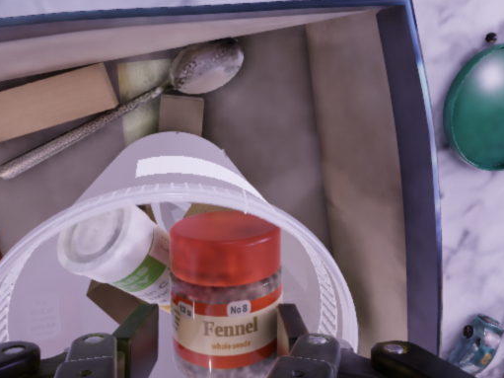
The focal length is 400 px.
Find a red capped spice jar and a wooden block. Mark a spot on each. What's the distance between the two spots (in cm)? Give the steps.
Red capped spice jar: at (212, 328), depth ~ 13.6 cm
Wooden block: at (86, 83), depth ~ 21.8 cm
Offset across the image ~ 12.6 cm
Depth offset = 21.8 - 13.6 = 8.2 cm
Distance = sqrt(offset across the image**2 + depth offset**2) = sqrt(12.6**2 + 8.2**2) = 15.0 cm
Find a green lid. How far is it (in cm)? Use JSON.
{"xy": [489, 112], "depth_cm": 28.2}
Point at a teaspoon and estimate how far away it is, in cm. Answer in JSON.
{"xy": [195, 71], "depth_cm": 23.9}
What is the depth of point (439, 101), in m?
0.278
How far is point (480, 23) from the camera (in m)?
0.267
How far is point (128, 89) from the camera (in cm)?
23.6
